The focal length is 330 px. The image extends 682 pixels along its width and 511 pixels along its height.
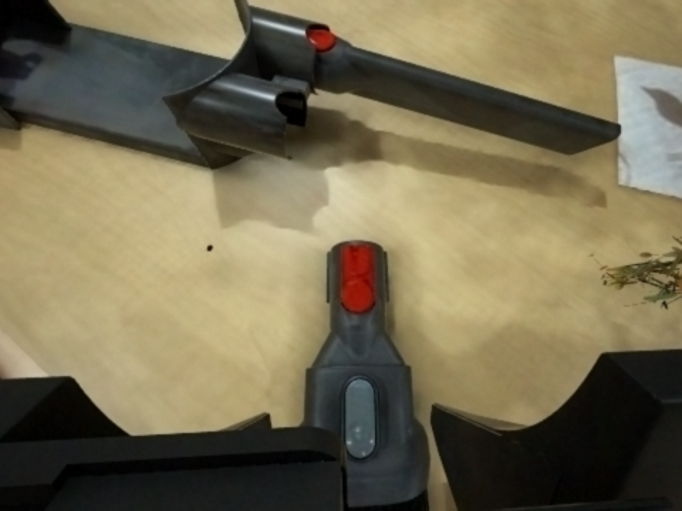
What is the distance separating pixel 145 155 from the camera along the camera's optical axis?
27.2 cm

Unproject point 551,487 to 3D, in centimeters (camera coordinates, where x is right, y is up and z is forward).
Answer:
(4.3, -4.7, 6.3)

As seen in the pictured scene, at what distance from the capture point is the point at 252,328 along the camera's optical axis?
22.4 centimetres

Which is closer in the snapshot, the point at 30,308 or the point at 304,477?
the point at 304,477

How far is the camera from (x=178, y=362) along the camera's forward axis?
21.9 cm

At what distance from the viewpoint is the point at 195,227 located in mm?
250

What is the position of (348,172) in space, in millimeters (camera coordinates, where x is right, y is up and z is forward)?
(8, 65, 260)

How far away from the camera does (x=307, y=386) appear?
18.4 centimetres

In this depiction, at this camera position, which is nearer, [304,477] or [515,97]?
[304,477]

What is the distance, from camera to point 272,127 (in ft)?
0.66

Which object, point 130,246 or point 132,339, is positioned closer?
point 132,339

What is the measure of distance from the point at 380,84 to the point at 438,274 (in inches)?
5.48

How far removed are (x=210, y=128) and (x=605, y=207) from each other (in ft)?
0.95

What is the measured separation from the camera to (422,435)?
17.5 cm

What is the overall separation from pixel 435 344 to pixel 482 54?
0.27 metres

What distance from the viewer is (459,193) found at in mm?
250

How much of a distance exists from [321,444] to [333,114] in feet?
0.91
